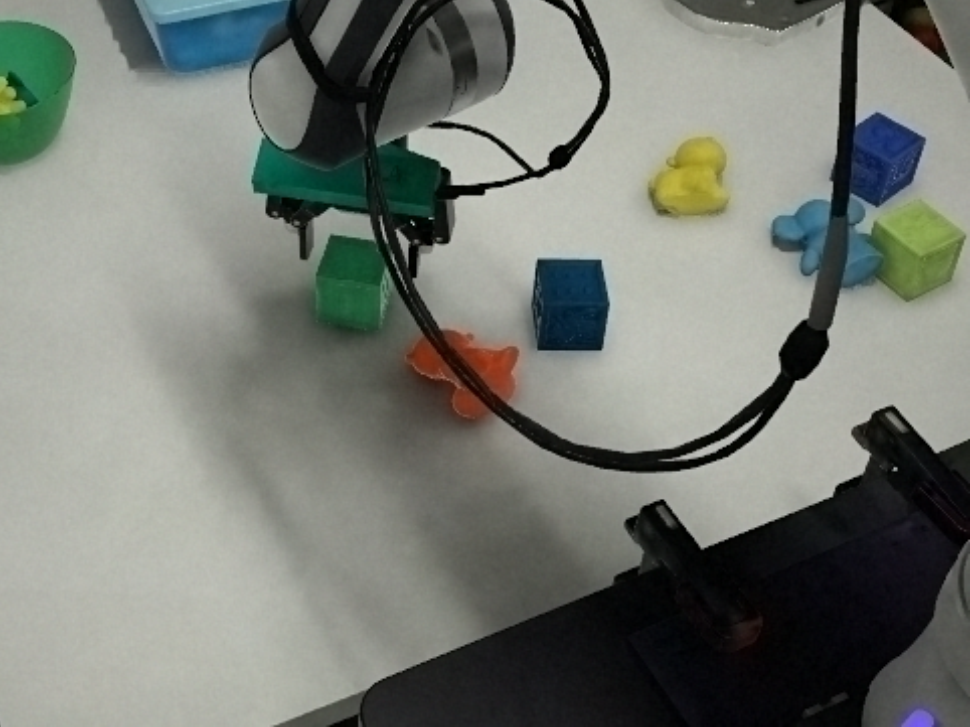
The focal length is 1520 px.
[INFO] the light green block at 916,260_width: 0.07 m.
